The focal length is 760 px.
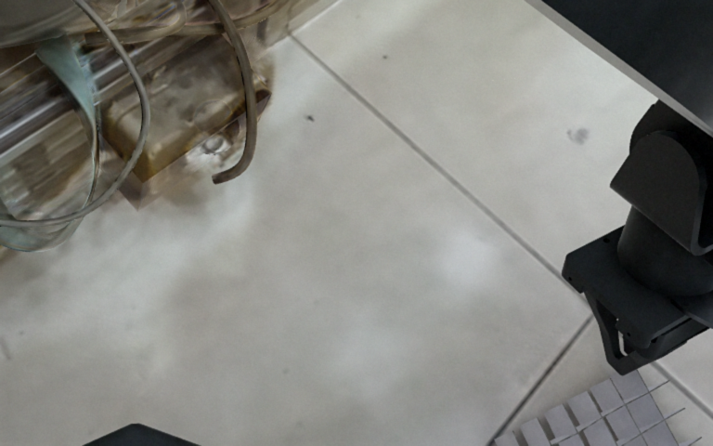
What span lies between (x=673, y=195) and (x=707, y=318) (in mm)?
80

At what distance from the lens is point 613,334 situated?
1.563 feet

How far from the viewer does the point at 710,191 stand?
0.346 metres

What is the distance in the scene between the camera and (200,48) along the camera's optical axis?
1.532 ft

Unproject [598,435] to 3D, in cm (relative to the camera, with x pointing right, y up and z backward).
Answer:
(15.3, -13.4, -47.9)

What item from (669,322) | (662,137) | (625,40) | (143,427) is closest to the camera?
(625,40)

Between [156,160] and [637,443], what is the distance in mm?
343

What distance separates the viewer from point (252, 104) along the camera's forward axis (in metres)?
0.454

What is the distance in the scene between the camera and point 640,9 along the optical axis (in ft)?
0.254

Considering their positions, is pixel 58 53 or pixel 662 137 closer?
pixel 662 137

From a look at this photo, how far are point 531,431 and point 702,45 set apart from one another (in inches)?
16.72

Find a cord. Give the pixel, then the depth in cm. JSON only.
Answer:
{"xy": [249, 21], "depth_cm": 46.2}

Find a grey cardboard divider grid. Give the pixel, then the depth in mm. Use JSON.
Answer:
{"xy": [629, 386], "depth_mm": 499}

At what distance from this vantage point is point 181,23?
0.433 m

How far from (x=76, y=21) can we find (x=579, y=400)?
37.6 centimetres

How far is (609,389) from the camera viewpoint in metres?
0.486

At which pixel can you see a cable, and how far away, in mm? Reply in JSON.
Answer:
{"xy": [37, 224], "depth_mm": 397}

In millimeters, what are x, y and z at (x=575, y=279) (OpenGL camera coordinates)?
(122, -31, -423)

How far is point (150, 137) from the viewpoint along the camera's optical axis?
44.1 centimetres

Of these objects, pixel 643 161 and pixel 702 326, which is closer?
pixel 643 161
